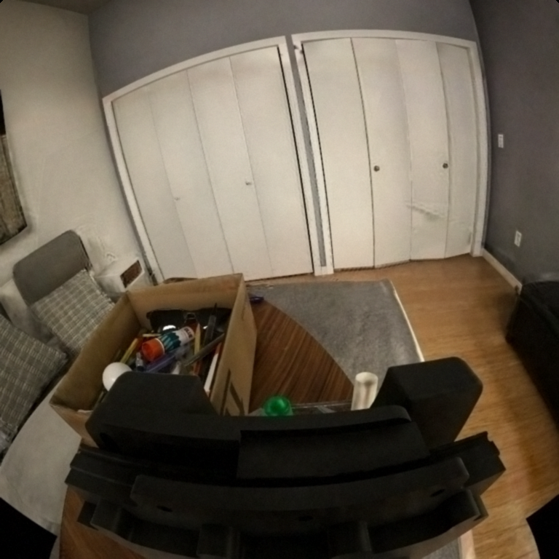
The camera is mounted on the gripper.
- the sunglasses at [177, 317] camera range: 36.7 cm.
- the point at [485, 336] camera range: 140.3 cm.
- the point at [555, 345] camera range: 82.5 cm.
- the point at [84, 359] camera range: 26.9 cm.
- the point at [279, 356] camera range: 37.3 cm.
- the point at [14, 399] camera range: 65.1 cm.
- depth of the point at [469, 356]: 132.0 cm.
- camera range to the point at [70, 253]: 145.8 cm.
